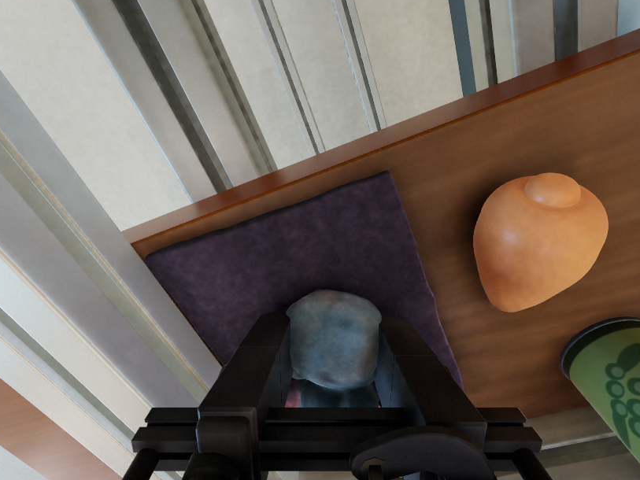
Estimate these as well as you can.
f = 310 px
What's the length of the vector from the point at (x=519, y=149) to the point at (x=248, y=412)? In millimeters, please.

Around 114 millimetres.

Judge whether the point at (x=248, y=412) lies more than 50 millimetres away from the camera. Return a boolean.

true

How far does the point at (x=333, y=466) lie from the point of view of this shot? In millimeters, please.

76 millimetres, roughly.

